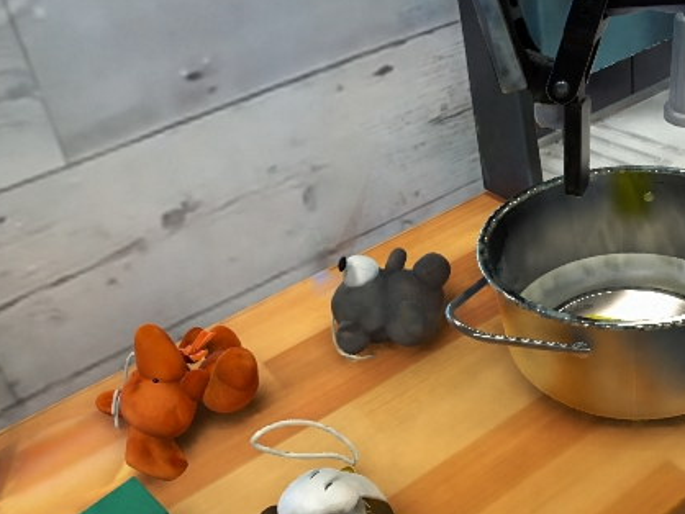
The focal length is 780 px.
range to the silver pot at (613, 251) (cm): 39.8
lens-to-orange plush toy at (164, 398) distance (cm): 35.9
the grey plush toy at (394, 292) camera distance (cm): 39.2
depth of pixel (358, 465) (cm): 33.8
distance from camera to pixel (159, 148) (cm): 40.0
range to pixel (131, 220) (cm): 40.8
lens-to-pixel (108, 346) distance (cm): 42.8
